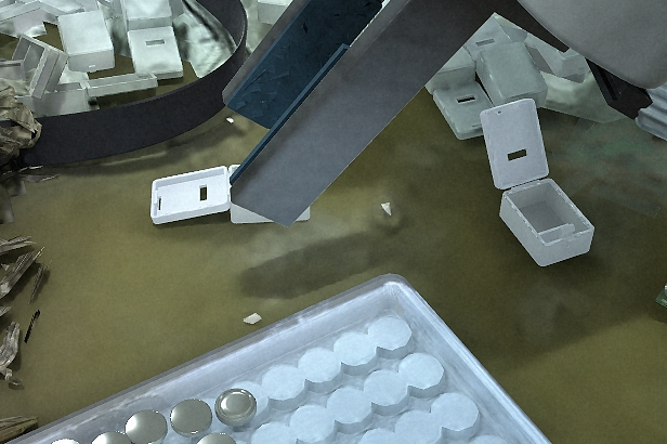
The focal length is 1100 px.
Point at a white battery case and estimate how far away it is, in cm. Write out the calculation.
Location: (549, 208)
Opposite edges: (493, 107), (564, 259)
Size in the image = √((564 - 493)² + (259 - 107)²) = 168 px
Physical size ≈ 5.4 cm
Depth = focal length · physical size / size in the image = 1100 · 5.4 / 168 = 35.4 cm
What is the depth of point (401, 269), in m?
0.350
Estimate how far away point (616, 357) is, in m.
0.321
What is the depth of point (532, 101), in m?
0.358
